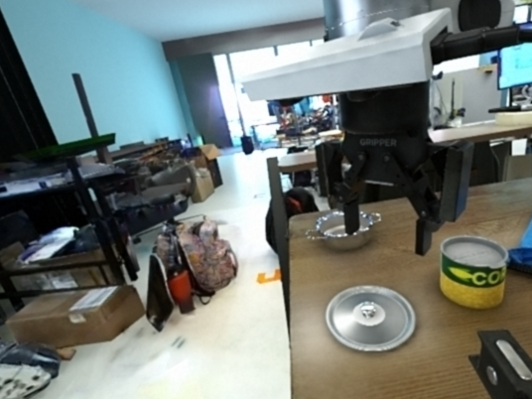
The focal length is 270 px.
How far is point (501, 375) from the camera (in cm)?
12.1
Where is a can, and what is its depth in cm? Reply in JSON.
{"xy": [464, 283], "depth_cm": 29.0}
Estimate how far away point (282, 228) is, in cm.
59.0
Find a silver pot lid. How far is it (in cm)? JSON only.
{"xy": [377, 320], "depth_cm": 29.3}
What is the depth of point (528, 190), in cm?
56.7
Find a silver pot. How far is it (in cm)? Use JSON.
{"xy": [333, 224], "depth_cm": 51.8}
